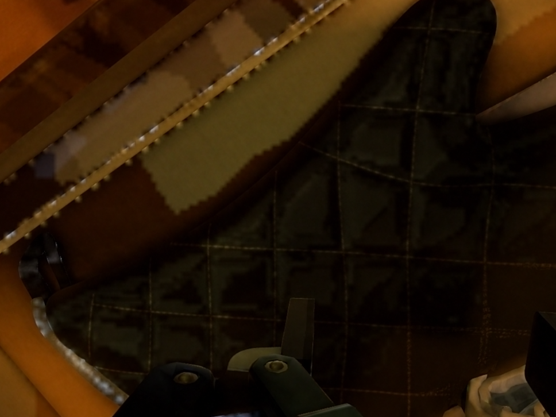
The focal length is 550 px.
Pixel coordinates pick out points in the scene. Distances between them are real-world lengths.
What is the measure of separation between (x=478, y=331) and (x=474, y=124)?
0.10m

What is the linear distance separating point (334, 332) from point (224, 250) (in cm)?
6.8

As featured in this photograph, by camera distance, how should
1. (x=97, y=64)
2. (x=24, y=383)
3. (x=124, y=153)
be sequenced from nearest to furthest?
1. (x=97, y=64)
2. (x=124, y=153)
3. (x=24, y=383)

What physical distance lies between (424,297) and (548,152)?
0.272 feet

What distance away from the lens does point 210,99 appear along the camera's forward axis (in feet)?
0.93

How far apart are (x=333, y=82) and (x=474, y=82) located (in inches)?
2.60

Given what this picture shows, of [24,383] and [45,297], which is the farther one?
[24,383]

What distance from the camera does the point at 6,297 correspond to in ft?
1.06

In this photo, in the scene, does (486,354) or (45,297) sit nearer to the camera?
(486,354)

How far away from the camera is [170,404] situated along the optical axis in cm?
10.0

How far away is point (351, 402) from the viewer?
0.27 m

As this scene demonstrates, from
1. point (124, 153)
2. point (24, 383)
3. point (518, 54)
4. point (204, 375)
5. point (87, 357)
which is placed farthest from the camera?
point (24, 383)

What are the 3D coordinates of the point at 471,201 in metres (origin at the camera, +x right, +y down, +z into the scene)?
(0.087, -0.003, 0.249)

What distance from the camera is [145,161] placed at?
294 millimetres

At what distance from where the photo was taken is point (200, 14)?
190mm

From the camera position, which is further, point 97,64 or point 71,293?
point 71,293

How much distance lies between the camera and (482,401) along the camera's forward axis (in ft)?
0.86

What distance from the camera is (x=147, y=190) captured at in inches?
11.74

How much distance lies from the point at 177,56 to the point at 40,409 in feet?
0.79

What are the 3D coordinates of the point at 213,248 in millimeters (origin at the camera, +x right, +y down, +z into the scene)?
(-33, 21, 281)

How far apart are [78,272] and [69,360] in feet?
0.16

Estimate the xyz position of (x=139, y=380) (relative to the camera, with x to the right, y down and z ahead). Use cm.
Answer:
(-7.2, 8.9, 28.1)

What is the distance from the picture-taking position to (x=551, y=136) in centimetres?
24.1
